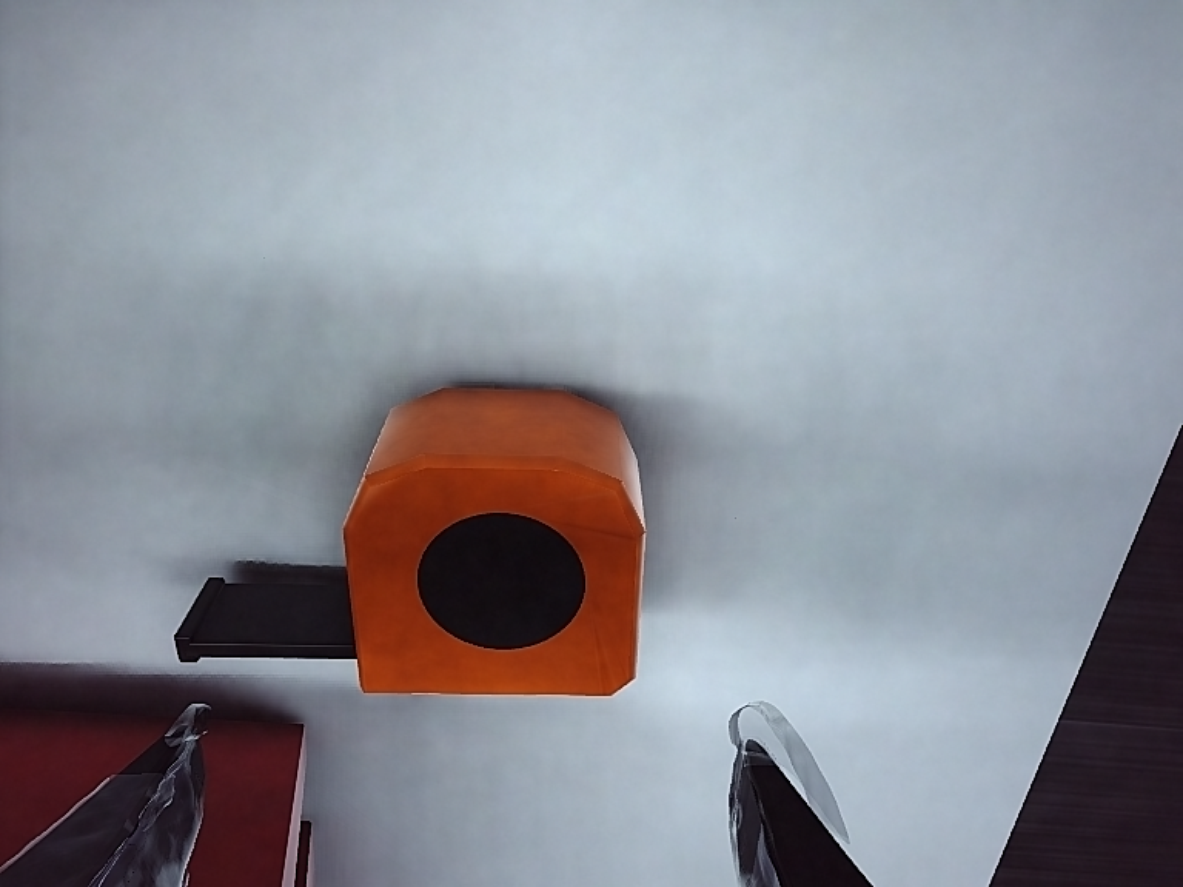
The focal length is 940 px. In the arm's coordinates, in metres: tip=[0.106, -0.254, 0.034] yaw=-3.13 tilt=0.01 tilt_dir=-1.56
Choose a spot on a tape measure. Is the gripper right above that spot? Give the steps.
Tape measure: at (441, 587)
Spot straight below the gripper: (496, 564)
Error right in the image ≈ -0.008 m
Error up in the image ≈ -0.004 m
Image right, in the arm's axes = (cos(yaw), sin(yaw)) = (cos(-3.13), sin(-3.13)) = (-1.000, -0.012)
Image up, in the arm's axes = (-sin(yaw), cos(yaw)) = (0.012, -1.000)
Move = error right × image right + error up × image up = -0.008 × (-1.000, -0.012) + (-0.004) × (0.012, -1.000) = (0.008, 0.004) m
Goal = tip + move = (0.106, -0.254) + (0.008, 0.004) = (0.114, -0.250) m
Length of the move = √(0.008² + 0.004²) = 0.009 m
Lined up (within 0.02 m)? 0.009 < 0.02, so yes
